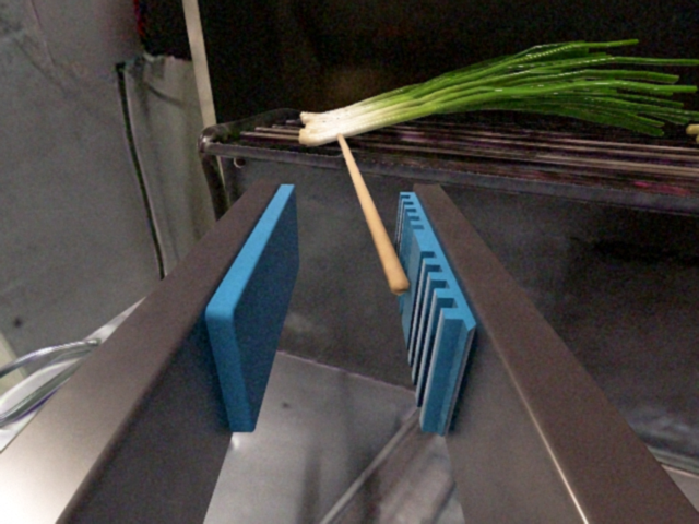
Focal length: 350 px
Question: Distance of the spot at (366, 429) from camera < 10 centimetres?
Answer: no

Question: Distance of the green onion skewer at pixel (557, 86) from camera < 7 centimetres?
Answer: no

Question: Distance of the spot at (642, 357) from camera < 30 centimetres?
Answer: yes

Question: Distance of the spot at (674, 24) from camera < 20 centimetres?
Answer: no

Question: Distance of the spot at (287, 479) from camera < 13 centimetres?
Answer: no

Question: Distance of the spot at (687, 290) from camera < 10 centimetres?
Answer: no

